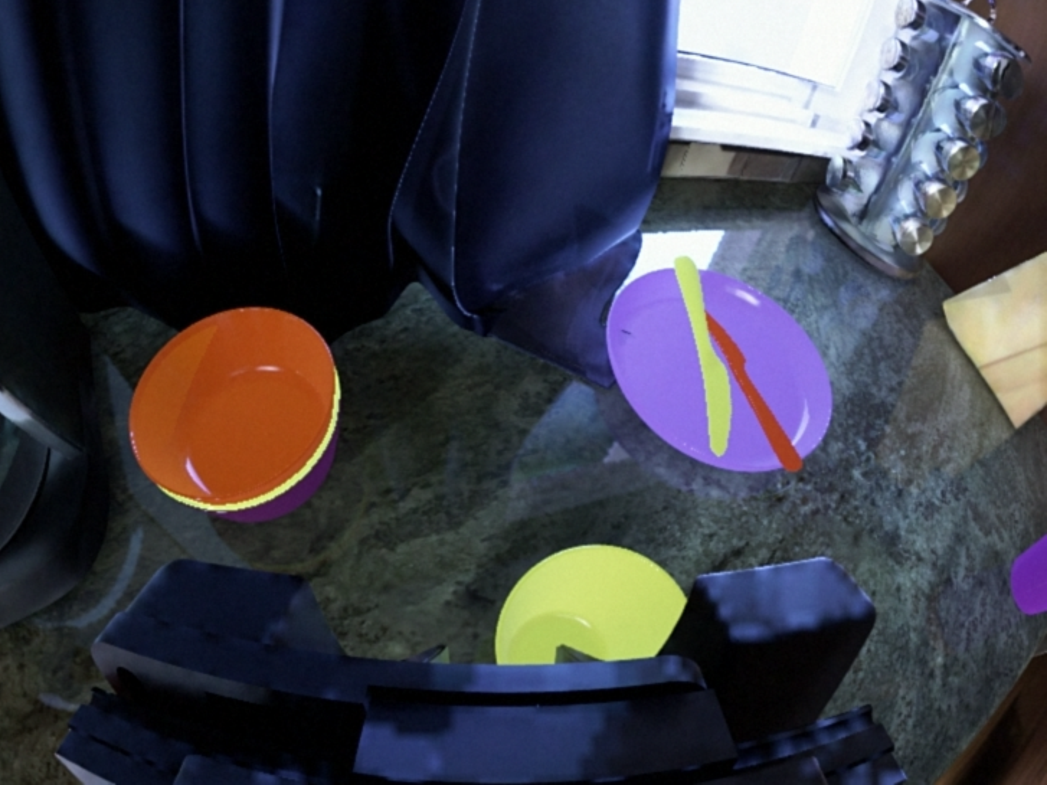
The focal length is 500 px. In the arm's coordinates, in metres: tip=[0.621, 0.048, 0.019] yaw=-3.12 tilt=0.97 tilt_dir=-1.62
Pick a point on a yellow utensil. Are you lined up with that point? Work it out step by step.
Yellow utensil: at (719, 421)
Going straight down, the gripper lands at: (497, 659)
Error right in the image ≈ 0.157 m
Error up in the image ≈ 0.153 m
Image right, in the arm's axes = (cos(yaw), sin(yaw)) = (cos(-3.12), sin(-3.12)) = (-1.000, -0.022)
Image up, in the arm's axes = (-sin(yaw), cos(yaw)) = (0.022, -1.000)
Move = error right × image right + error up × image up = 0.157 × (-1.000, -0.022) + 0.153 × (0.022, -1.000) = (-0.154, -0.156) m
Goal = tip + move = (0.621, 0.048) + (-0.154, -0.156) = (0.467, -0.108) m
Distance to move = √((-0.154)² + (-0.156)²) = 0.219 m
Lined up (within 0.02 m)? 0.219 ≥ 0.02, so no
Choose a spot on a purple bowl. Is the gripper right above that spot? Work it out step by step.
Purple bowl: at (317, 477)
Going straight down, the gripper lands at: (497, 659)
Error right in the image ≈ -0.090 m
Error up in the image ≈ 0.092 m
Image right, in the arm's axes = (cos(yaw), sin(yaw)) = (cos(-3.12), sin(-3.12)) = (-1.000, -0.022)
Image up, in the arm's axes = (-sin(yaw), cos(yaw)) = (0.022, -1.000)
Move = error right × image right + error up × image up = -0.090 × (-1.000, -0.022) + 0.092 × (0.022, -1.000) = (0.092, -0.090) m
Goal = tip + move = (0.621, 0.048) + (0.092, -0.090) = (0.713, -0.042) m
Distance to move = √(0.092² + (-0.090)²) = 0.129 m
Lined up (within 0.02 m)? 0.129 ≥ 0.02, so no
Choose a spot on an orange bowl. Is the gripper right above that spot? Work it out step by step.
Orange bowl: at (245, 376)
Going straight down, the gripper lands at: (497, 659)
Error right in the image ≈ -0.155 m
Error up in the image ≈ 0.159 m
Image right, in the arm's axes = (cos(yaw), sin(yaw)) = (cos(-3.12), sin(-3.12)) = (-1.000, -0.022)
Image up, in the arm's axes = (-sin(yaw), cos(yaw)) = (0.022, -1.000)
Move = error right × image right + error up × image up = -0.155 × (-1.000, -0.022) + 0.159 × (0.022, -1.000) = (0.158, -0.156) m
Goal = tip + move = (0.621, 0.048) + (0.158, -0.156) = (0.779, -0.108) m
Distance to move = √(0.158² + (-0.156)²) = 0.222 m
Lined up (within 0.02 m)? 0.222 ≥ 0.02, so no
